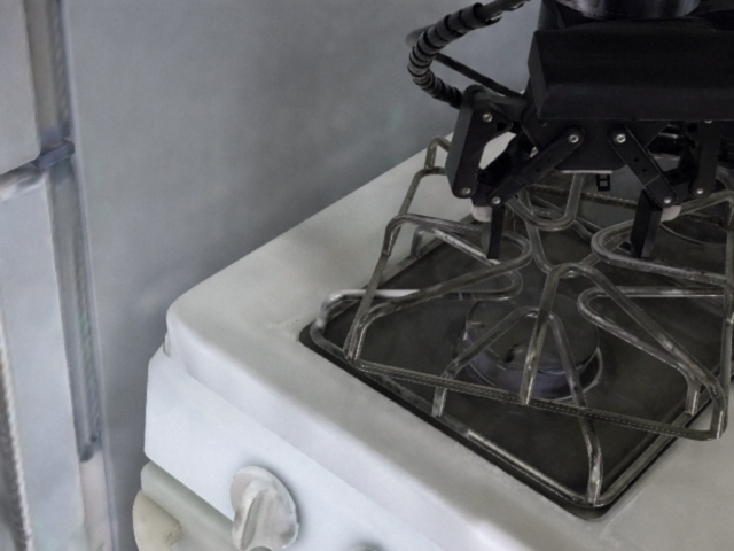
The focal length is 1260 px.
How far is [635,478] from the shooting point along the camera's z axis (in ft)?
2.32

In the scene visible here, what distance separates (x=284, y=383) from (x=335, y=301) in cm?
6.3

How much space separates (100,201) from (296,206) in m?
0.20

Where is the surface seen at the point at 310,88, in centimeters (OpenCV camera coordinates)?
(-3.9, -12.8, 86.1)

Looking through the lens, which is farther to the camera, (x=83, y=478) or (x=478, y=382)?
(x=83, y=478)

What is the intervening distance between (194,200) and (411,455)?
0.770 feet

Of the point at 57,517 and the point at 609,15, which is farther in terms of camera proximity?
the point at 57,517

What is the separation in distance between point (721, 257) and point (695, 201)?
129 millimetres

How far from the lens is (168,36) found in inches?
28.79

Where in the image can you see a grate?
(707, 378)

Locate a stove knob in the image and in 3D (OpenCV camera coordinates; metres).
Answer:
[259,504], at (-0.063, 0.135, 0.740)

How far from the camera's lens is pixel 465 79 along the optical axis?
1.02 meters

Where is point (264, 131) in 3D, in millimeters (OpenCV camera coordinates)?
(-69, -96, 842)

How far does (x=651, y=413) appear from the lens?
778 mm

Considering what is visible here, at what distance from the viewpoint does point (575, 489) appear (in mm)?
725

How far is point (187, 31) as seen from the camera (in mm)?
742

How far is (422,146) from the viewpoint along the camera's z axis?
101.2 cm

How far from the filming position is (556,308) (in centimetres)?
80.8

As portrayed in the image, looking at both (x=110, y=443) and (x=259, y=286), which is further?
(x=110, y=443)
